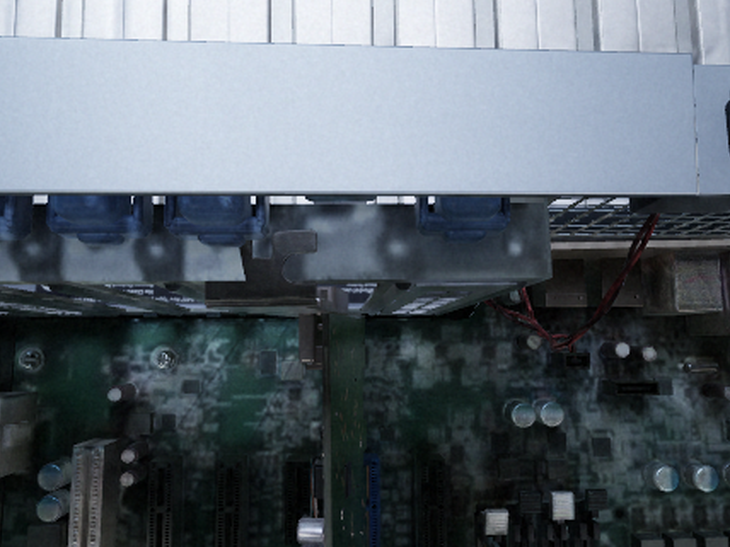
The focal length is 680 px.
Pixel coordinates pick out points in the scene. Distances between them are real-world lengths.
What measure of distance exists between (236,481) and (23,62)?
0.157 metres

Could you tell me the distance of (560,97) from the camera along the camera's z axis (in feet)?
0.252

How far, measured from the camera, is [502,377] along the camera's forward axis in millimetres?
223

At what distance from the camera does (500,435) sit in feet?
0.717

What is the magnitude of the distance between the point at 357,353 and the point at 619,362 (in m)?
0.093

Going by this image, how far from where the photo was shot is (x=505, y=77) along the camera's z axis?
77 mm

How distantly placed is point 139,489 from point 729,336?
20.1 centimetres

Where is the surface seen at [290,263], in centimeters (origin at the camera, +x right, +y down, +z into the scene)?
(-1.3, -0.2, 11.6)

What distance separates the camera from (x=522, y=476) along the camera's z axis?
0.721 feet

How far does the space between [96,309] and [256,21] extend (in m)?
0.129

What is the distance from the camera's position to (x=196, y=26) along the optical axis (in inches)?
10.17

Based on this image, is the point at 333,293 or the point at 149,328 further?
the point at 149,328

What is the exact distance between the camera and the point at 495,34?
0.267 metres

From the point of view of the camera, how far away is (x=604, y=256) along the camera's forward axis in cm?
21.0

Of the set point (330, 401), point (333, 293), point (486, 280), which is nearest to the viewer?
point (486, 280)

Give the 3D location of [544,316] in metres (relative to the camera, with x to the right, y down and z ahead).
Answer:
(0.060, 0.014, 0.226)

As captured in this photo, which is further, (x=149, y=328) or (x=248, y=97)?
(x=149, y=328)

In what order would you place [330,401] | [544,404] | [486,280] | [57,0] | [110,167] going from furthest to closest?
[57,0]
[544,404]
[330,401]
[486,280]
[110,167]

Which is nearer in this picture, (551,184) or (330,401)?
(551,184)

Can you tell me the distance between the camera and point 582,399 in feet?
0.734

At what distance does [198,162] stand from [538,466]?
0.181 metres

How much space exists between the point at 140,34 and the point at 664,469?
23.9cm

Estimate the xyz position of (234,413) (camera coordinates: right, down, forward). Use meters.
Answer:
(-0.042, 0.045, 0.219)
